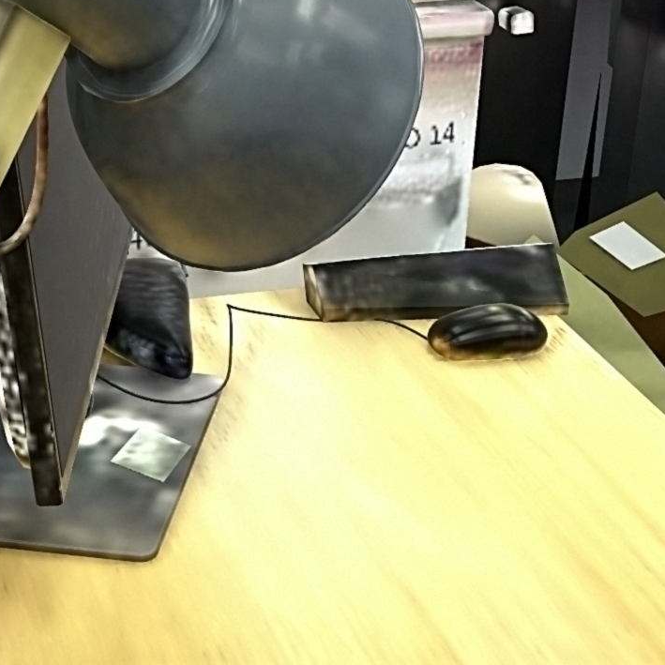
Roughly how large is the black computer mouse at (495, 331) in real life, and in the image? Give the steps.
Physical size ≈ 10.7 cm
Opposite edges: (426, 336), (546, 328)
Size in pixels = √((546 − 426)² + (336 − 328)²) = 120 px
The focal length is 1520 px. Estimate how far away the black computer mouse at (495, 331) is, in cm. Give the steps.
Depth = focal length × physical size / size in pixels = 1520 × 10.7 / 120 = 135.5 cm
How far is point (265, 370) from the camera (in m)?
1.276
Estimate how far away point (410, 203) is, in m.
1.615
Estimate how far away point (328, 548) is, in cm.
104.8
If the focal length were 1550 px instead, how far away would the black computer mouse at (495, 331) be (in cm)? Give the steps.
Depth = focal length × physical size / size in pixels = 1550 × 10.7 / 120 = 138.2 cm
